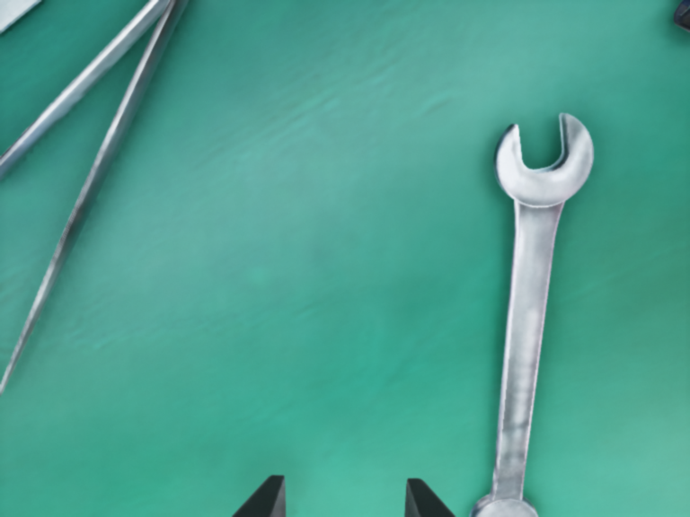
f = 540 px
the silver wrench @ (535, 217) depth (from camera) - 12.8 centimetres.
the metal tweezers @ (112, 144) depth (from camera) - 12.0 centimetres.
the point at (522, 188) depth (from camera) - 12.5 centimetres.
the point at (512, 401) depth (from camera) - 14.3 centimetres.
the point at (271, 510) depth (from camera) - 8.8 centimetres.
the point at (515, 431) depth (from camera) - 14.6 centimetres.
